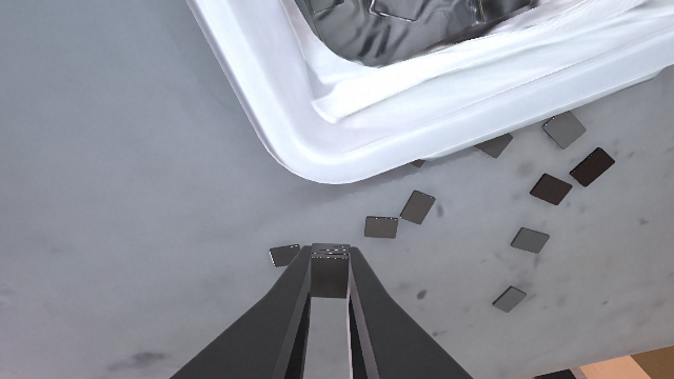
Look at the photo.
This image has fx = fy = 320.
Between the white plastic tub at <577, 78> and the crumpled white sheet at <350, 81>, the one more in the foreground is the white plastic tub.
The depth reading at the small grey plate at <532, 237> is 185 mm.
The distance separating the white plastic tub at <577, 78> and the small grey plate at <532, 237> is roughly 120 mm.
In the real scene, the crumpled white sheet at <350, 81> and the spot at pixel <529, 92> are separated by 67 mm, point to point.
